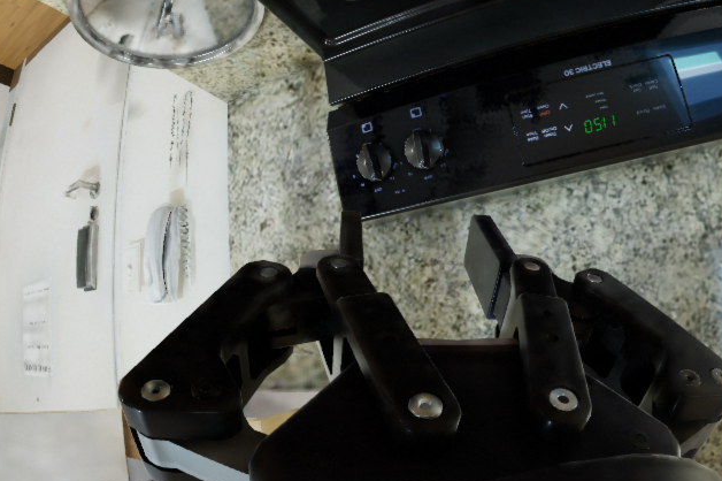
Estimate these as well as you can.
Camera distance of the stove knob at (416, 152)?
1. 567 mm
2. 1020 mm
1
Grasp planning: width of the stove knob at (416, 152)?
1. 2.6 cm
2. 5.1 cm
2
